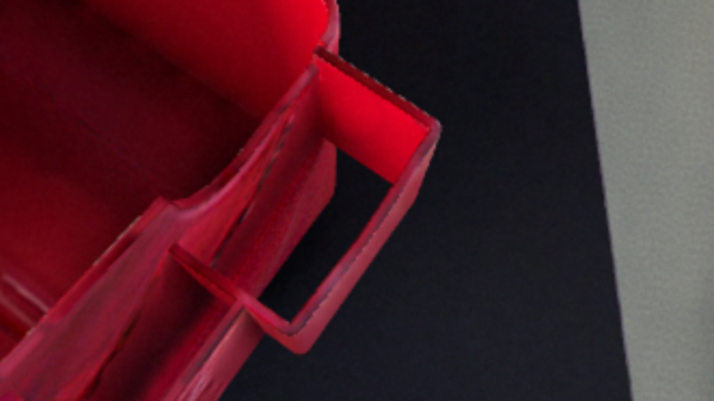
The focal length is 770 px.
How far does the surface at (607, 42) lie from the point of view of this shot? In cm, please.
The surface at (607, 42) sits 110.0 cm from the camera.
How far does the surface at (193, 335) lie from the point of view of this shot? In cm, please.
The surface at (193, 335) sits 19.5 cm from the camera.
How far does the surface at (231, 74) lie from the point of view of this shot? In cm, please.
The surface at (231, 74) sits 23.5 cm from the camera.
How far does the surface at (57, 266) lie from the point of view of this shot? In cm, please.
The surface at (57, 266) sits 24.9 cm from the camera.
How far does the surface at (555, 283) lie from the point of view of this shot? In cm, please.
The surface at (555, 283) sits 25.5 cm from the camera.
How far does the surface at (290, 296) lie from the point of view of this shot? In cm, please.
The surface at (290, 296) sits 25.1 cm from the camera.
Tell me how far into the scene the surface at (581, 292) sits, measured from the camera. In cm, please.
From where the picture was taken, the surface at (581, 292) is about 25.5 cm away.
